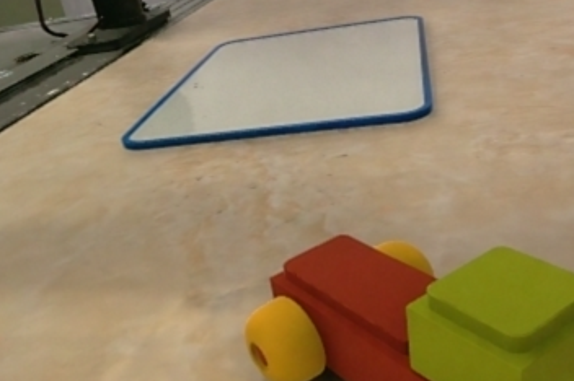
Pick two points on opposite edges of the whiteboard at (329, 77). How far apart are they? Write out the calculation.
Real span: about 21.5 cm
Endpoints: (161, 98), (428, 66)
Span in the image = sqrt((428 - 161)^2 + (98 - 66)^2) = 269 px
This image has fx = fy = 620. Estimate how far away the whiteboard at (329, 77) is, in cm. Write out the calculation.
Depth = focal length * real span / span in the image = 620 * 21.5 / 269 = 49.6 cm
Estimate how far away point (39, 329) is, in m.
0.251
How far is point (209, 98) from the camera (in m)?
0.491
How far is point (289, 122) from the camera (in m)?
0.407
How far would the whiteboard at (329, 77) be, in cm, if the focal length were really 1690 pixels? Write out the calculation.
Depth = focal length * real span / span in the image = 1690 * 21.5 / 269 = 135.1 cm
